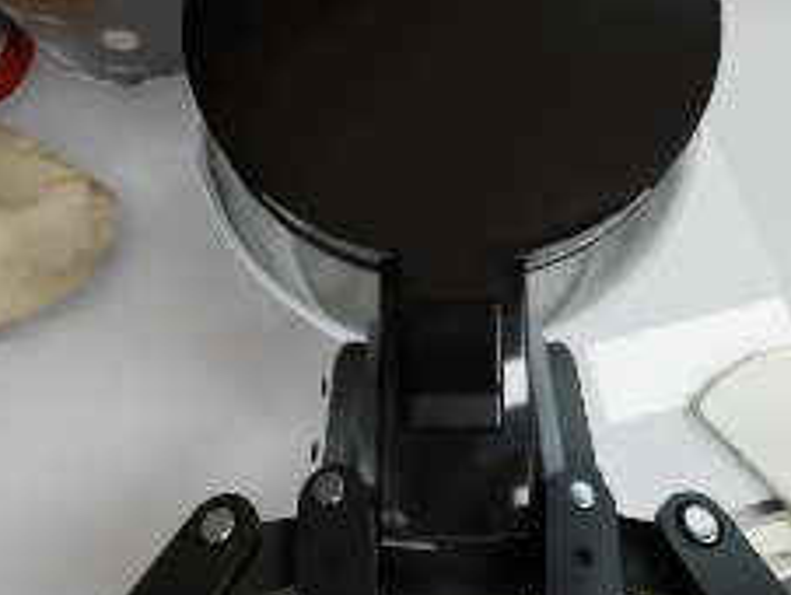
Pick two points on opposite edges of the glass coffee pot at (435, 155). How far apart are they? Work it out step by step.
Physical size ≈ 11.0 cm
Opposite edges: (193, 100), (636, 279)
Apparent size = √((636 - 193)² + (279 - 100)²) = 478 px
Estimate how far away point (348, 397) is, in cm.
11.4
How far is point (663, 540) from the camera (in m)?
0.089
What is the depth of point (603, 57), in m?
0.112
